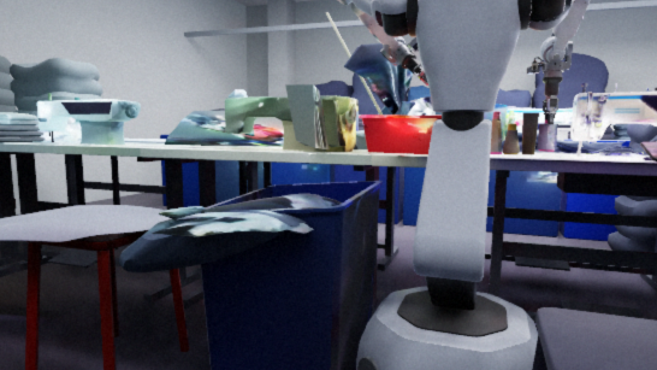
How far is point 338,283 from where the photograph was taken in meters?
1.220

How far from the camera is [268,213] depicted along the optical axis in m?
1.191

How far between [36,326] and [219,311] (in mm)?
638

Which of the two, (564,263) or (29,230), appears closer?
(29,230)

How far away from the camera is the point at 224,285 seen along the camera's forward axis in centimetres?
129.2

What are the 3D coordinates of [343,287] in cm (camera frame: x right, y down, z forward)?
(4.5, 29.8, 125.2)

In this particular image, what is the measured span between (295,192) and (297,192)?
0.43 inches

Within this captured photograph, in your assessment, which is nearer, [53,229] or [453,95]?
[453,95]

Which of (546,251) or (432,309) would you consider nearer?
(432,309)

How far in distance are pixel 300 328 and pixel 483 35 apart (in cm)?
97.0

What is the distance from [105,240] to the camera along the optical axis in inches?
51.71

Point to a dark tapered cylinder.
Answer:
[527, 117]

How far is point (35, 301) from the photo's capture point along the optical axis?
1.427 meters

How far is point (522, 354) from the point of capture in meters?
1.084

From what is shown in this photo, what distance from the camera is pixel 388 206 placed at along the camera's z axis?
2.726 meters

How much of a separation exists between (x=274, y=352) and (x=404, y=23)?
1.061m

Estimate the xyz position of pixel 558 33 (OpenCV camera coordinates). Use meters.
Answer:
(0.810, -0.532, 1.490)

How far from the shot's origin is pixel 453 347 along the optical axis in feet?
3.565

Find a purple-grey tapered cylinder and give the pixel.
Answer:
(544, 140)
